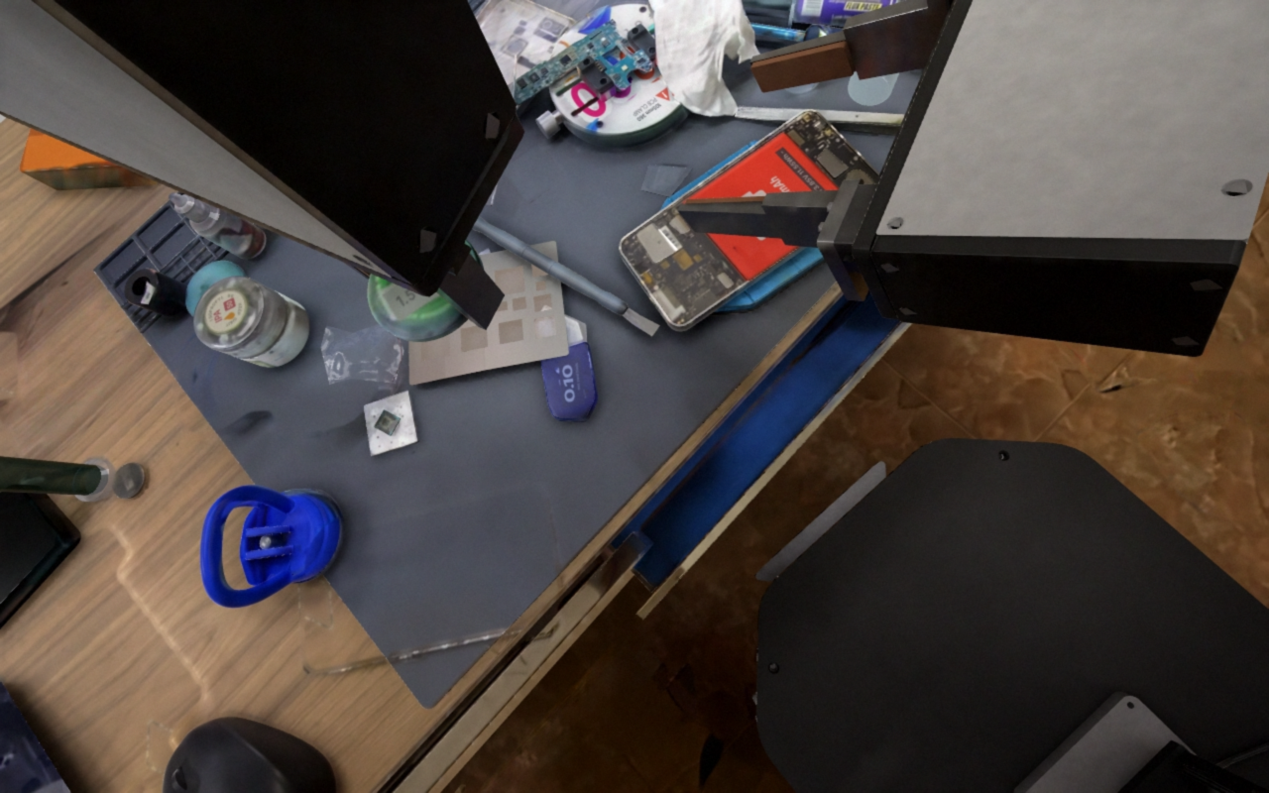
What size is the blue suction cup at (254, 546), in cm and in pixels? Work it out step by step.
True span ~ 7.4 cm
Edges: (200, 546), (342, 546)
Apparent span = 342 - 200 = 142 px
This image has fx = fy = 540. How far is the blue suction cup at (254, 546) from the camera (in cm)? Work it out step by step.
Depth = focal length * true span / apparent span = 540 * 7.4 / 142 = 28.1 cm
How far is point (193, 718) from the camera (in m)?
0.317
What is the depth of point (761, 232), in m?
0.225
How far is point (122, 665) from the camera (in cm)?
33.0
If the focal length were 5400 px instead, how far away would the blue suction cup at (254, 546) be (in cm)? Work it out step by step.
Depth = focal length * true span / apparent span = 5400 * 7.4 / 142 = 281.4 cm
